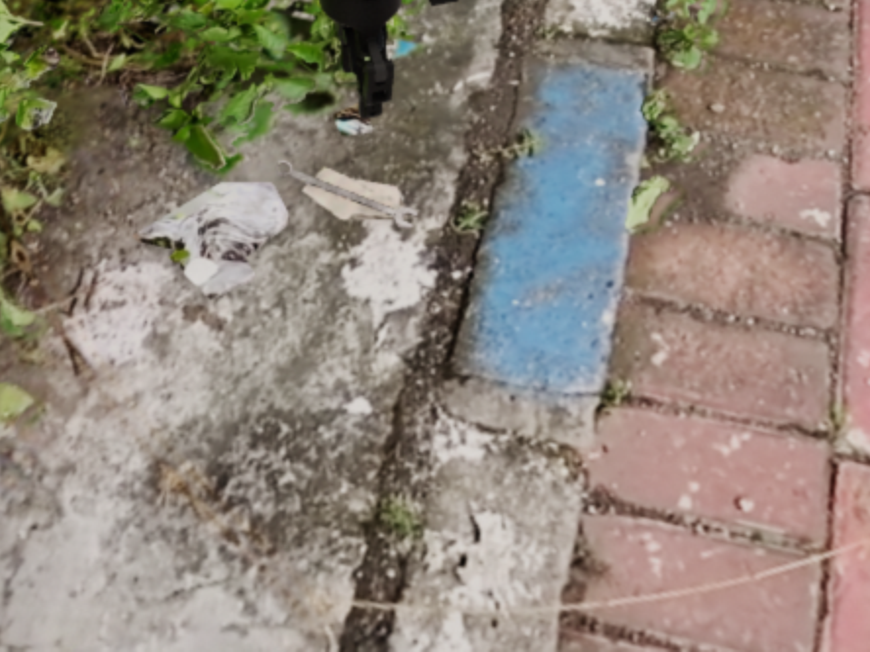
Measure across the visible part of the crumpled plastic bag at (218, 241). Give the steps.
Real size ≈ 11.3 cm
Edge pixels: (180, 265), (282, 203)
Size in pixels = sqrt((282 - 180)^2 + (265 - 203)^2) = 119 px
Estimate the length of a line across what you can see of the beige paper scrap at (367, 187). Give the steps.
Real size ≈ 8.7 cm
Edge pixels: (319, 169), (401, 200)
Size in pixels = sqrt((401 - 319)^2 + (200 - 169)^2) = 88 px
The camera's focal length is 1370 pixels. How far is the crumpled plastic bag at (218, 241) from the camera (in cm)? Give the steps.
Distance = focal length * real size / size in pixels = 1370 * 11.3 / 119 = 130.1 cm
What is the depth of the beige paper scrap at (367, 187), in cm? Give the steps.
Distance = focal length * real size / size in pixels = 1370 * 8.7 / 88 = 135.4 cm
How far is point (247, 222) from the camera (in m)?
1.28
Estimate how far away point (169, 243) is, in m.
1.26
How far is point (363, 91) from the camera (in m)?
1.26
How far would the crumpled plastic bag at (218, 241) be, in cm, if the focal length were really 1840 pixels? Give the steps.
Distance = focal length * real size / size in pixels = 1840 * 11.3 / 119 = 174.7 cm
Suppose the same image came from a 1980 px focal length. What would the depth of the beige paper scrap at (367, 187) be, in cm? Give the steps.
Distance = focal length * real size / size in pixels = 1980 * 8.7 / 88 = 195.8 cm
